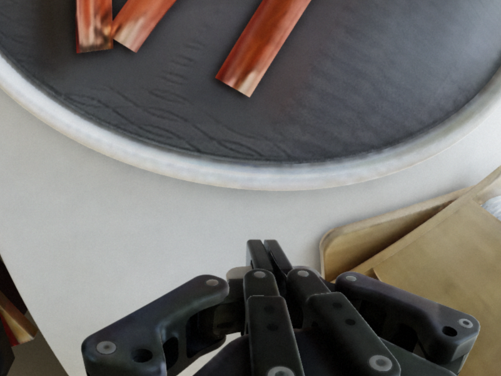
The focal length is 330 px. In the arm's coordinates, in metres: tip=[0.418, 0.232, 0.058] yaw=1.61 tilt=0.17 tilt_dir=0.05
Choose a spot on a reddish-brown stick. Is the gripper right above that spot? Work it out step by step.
Reddish-brown stick: at (277, 24)
Going straight down, the gripper lands at: (247, 203)
Offset right in the picture: about 0.006 m
Offset up in the picture: about 0.116 m
Picture right, in the arm's axes = (cos(yaw), sin(yaw)) = (cos(1.61), sin(1.61)) = (-0.039, 0.999)
Picture up, in the arm's axes = (-sin(yaw), cos(yaw)) = (-0.999, -0.039)
Move = offset right * picture right + offset up * picture up = 0.006 * (-0.039, 0.999) + 0.116 * (-0.999, -0.039) = (-0.116, 0.001) m
New position = tip + move = (0.418, 0.232) + (-0.116, 0.001) = (0.302, 0.233) m
Length of the move = sqrt((-0.116)^2 + 0.001^2) = 0.116 m
Lined up (within 0.02 m)? 0.116 >= 0.02, so no
